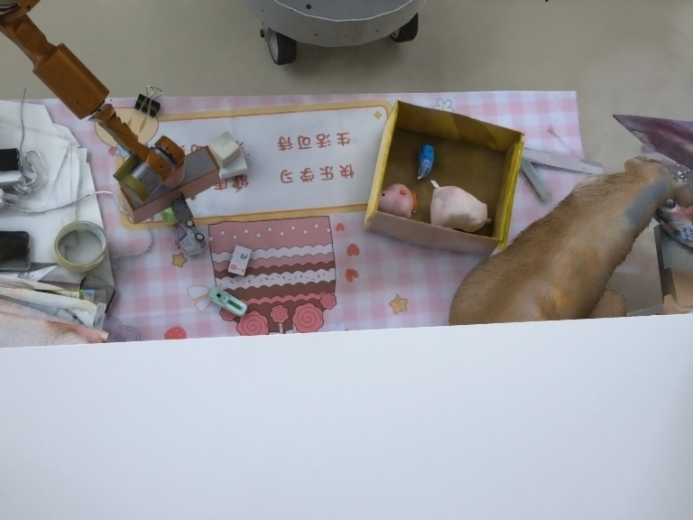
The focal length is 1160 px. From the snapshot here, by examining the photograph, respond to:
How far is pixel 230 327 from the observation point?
6.601 ft

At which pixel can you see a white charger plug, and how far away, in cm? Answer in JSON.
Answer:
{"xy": [236, 168], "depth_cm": 205.2}

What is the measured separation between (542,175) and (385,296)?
0.381 m

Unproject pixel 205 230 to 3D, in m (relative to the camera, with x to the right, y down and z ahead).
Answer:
(-0.248, -0.052, 2.045)

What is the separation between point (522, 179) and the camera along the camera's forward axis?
2.152 metres

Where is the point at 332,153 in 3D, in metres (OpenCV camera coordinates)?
(-0.025, -0.194, 2.112)

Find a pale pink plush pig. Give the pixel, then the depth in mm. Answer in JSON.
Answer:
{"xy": [455, 207], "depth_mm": 2037}

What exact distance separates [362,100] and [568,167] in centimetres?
40.2

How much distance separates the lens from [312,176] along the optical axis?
209.6cm

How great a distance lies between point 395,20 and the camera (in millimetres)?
2674

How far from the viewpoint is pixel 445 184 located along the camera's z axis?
2.124 metres

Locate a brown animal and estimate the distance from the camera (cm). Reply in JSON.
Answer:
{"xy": [548, 253], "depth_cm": 201.3}

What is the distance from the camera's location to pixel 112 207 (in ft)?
6.663

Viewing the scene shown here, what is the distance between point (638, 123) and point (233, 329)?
1.055m

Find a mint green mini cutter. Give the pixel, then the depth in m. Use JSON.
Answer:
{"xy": [226, 300], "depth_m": 2.003}

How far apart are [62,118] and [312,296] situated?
1.778 feet

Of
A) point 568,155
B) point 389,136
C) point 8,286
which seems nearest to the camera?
point 8,286

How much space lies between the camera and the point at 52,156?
6.627 ft

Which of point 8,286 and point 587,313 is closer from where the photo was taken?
point 8,286

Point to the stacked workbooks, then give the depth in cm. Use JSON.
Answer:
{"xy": [35, 300], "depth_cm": 186.2}

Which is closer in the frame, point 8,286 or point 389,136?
point 8,286

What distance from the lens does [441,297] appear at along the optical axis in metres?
2.078
